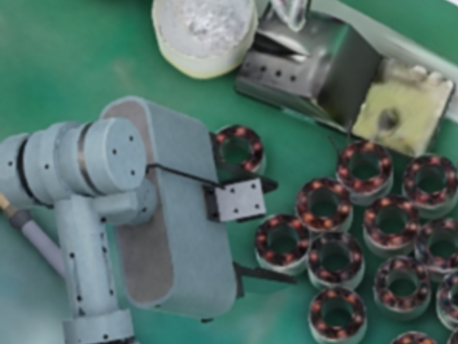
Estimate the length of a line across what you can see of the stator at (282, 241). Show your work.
Physical size ≈ 4.5 cm
Opposite edges: (255, 235), (310, 249)
Apparent size = √((310 − 255)² + (249 − 235)²) = 57 px
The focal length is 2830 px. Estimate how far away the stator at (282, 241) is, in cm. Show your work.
Depth = focal length × physical size / apparent size = 2830 × 4.5 / 57 = 223.4 cm
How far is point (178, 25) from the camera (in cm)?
228.8
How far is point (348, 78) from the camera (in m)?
2.256
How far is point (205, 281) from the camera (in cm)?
206.5
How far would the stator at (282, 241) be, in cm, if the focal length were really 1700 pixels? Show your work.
Depth = focal length × physical size / apparent size = 1700 × 4.5 / 57 = 134.2 cm
